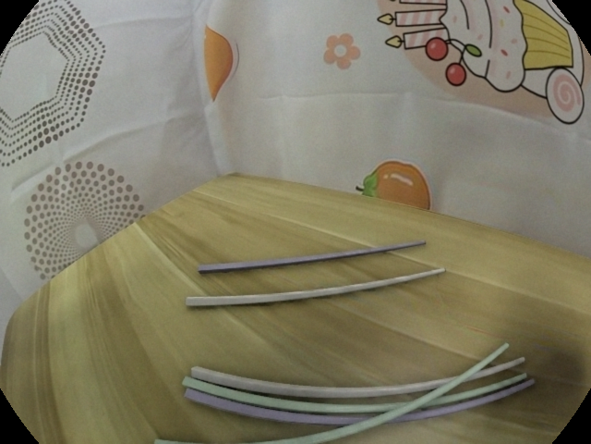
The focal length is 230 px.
Operator: Depth to the green chopstick at (447, 387), please. Give it in mm. Return JSON.
Robot: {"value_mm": 92}
Operator: How far off is the lavender chopstick at (336, 255) from whoever took this picture in mm? Return JSON.
Robot: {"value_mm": 222}
Operator: Is the distance from the camera to pixel (141, 295) greater than the distance to pixel (224, 435)? Return JSON.
Robot: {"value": true}
Operator: Would pixel (342, 388) be farther from the viewpoint than pixel (324, 332)? Return JSON.
Robot: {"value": false}
Operator: Next, the distance between pixel (470, 343) and the lavender chopstick at (336, 255). Give it in mm. Return JSON.
Robot: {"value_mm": 146}
Operator: Tell me the distance from the camera to pixel (470, 343). Give it in mm. Return JSON.
Robot: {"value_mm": 120}
Operator: What's the as-the-crow-flies distance from the green chopstick at (447, 387) to pixel (324, 332) in mm? Return JSON.
Robot: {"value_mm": 96}
Operator: How far from the camera would you say pixel (189, 413) is in mm? Return JSON.
Robot: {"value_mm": 108}
